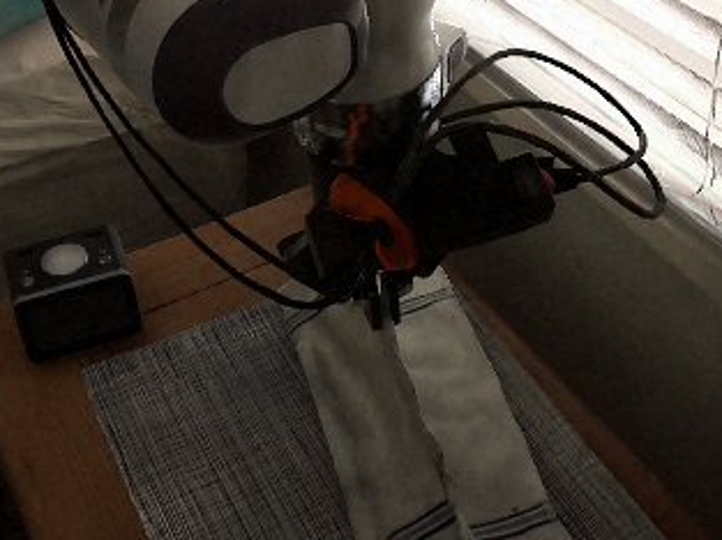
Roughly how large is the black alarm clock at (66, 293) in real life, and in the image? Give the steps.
Actual span ≈ 9.9 cm
Edges: (11, 310), (131, 274)
Span in pixels = √((131 − 11)² + (310 − 274)²) = 125 px
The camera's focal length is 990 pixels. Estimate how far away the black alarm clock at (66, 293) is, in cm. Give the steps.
Depth = focal length × actual span ÷ span in pixels = 990 × 9.9 ÷ 125 = 78.4 cm
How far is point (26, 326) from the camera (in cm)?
81.9
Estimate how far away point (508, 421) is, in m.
0.786
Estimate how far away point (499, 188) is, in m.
0.531
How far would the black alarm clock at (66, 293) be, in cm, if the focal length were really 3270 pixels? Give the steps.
Depth = focal length × actual span ÷ span in pixels = 3270 × 9.9 ÷ 125 = 259.0 cm
